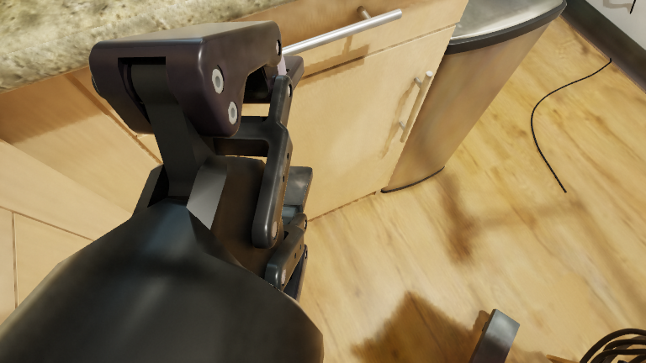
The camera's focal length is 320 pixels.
(1) Give an estimate of the distance between the spot at 564,277 and the spot at 113,133. Use m.
Solution: 1.209
(2) Of the spot at 553,290 and the spot at 113,133, which lies nearer to the camera?
Solution: spot at 113,133
(3) Find which of the spot at 564,277 and the spot at 446,131 lies farther from the camera.
Solution: spot at 564,277
(4) Checking: how far is the spot at 497,83 from my camera right now? Use m.
Solution: 0.690
(5) Is the spot at 588,2 more remote from the camera than the spot at 256,76? Reply YES or NO.
Solution: YES.
(6) Estimate the true distance between the spot at 588,2 and the spot at 497,83. Use m.
Solution: 1.116
